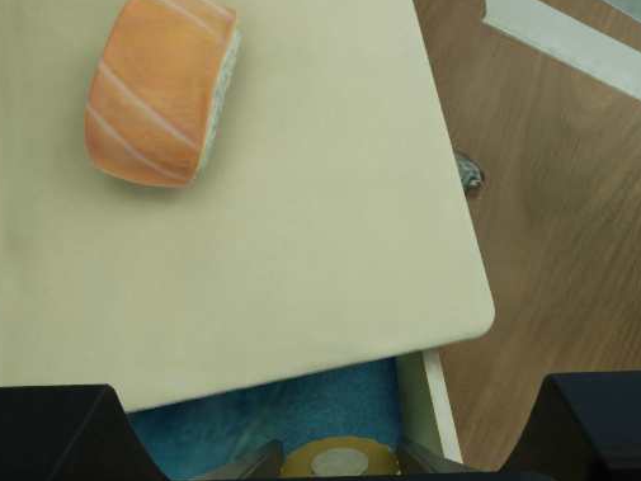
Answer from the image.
How far away from the viewer does point (446,314) sit in inches? Number only.
6.0
Is the distance from the camera to point (291,18) greater than the distance to point (585,241)? Write 1 for yes and 0 for no.
0
Compared with point (32,278), is point (425,26) farther from the camera? Write 1 for yes and 0 for no.
1
So how far away from us is point (182,221) in this picture in inches? Number only.
5.9
Where along the depth axis is point (425,198), counting from the camera in inches? Number only.
6.3
